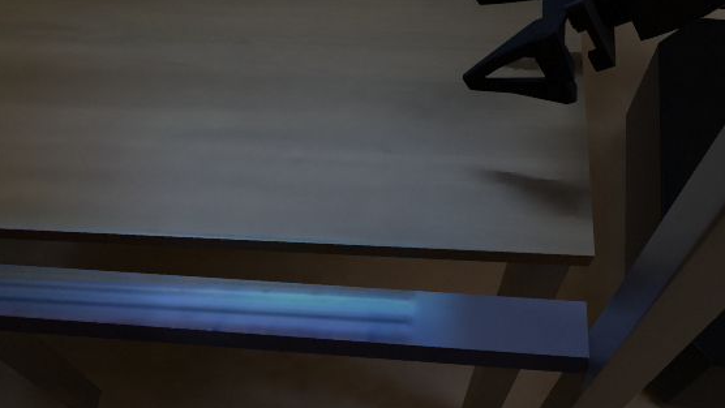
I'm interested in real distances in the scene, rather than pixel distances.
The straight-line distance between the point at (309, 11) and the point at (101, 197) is 26.1 centimetres.
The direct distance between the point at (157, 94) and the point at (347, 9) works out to 19.4 centimetres.
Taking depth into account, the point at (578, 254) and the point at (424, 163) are 14.3 centimetres apart.
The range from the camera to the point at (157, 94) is 71.3 centimetres.
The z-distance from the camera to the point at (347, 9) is 75.3 centimetres.
